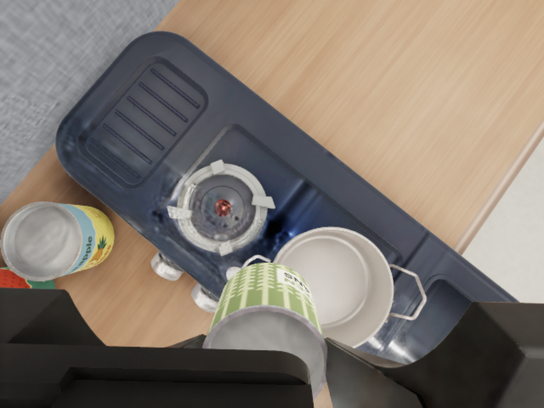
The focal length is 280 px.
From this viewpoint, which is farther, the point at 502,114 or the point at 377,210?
the point at 502,114

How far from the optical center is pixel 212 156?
0.248 m

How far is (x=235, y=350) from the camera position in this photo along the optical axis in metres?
0.037

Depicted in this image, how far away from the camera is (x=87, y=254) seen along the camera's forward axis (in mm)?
243

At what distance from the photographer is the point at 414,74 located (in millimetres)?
303

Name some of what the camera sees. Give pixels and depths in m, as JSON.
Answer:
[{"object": "pineapple can", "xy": [98, 239], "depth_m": 0.255}]

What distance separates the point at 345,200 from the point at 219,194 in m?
0.108

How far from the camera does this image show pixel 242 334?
0.145 meters

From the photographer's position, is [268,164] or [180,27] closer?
[268,164]

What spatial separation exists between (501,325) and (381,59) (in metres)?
0.321

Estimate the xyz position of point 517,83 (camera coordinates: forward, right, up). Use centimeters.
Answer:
(30.6, 26.4, 13.0)

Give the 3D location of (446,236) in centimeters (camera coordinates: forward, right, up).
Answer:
(29.4, 18.1, -3.4)

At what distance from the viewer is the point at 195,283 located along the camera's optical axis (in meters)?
0.283

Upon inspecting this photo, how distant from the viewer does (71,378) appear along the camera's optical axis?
3.4cm

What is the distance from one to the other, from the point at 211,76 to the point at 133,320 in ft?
0.795

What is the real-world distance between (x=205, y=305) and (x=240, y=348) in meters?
0.107

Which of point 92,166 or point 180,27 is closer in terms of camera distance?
point 92,166

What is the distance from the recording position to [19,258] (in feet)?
0.776
